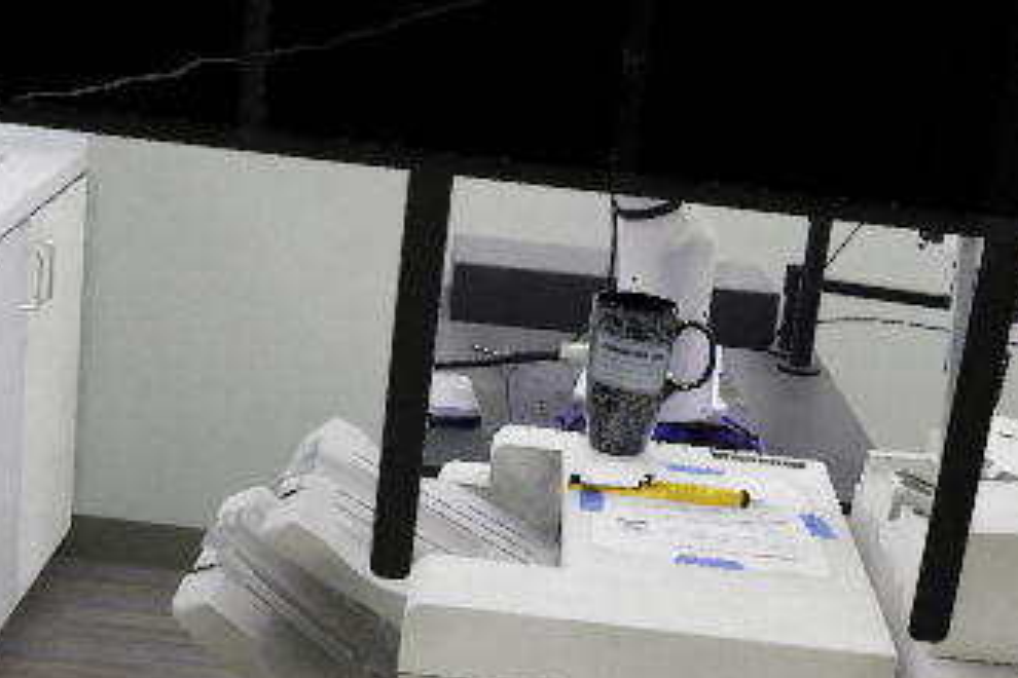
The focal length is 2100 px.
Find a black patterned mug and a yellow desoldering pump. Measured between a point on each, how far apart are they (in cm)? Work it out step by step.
Black patterned mug: pixel (640, 343), depth ≈ 210.1 cm
Yellow desoldering pump: pixel (695, 494), depth ≈ 202.1 cm
Offset across the image ≈ 16.2 cm
Depth offset = 210.1 - 202.1 = 8.0 cm
Total distance = √(offset across the image² + depth offset²) = √(16.2² + 8.0²) = 18.1 cm
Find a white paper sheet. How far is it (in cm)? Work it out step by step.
Position in the image: (754, 528)
Edge pixels: (580, 501), (835, 533)
Size in the image = √((835 - 580)² + (533 - 501)²) = 257 px
Real size ≈ 24.5 cm
Depth = focal length · real size / size in the image = 2100 · 24.5 / 257 = 200.2 cm
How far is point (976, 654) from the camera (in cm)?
167.6
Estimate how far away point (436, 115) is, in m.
1.376
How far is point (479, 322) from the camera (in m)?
2.999
